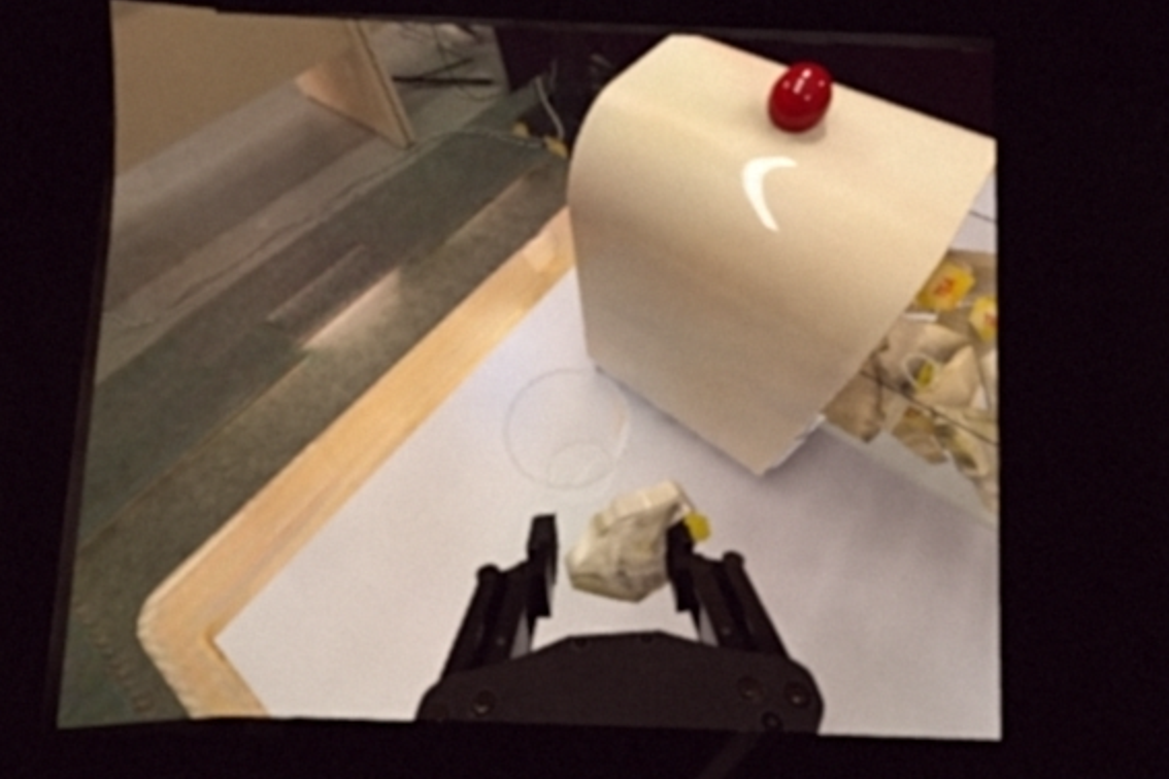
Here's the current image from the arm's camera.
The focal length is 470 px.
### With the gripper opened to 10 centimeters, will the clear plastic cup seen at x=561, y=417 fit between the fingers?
yes

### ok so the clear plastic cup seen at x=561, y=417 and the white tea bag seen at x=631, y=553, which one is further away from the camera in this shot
the clear plastic cup

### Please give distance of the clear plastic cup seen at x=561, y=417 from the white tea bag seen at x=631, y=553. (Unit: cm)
17.1 centimeters

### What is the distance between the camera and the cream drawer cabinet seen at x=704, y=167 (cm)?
19.2 centimeters

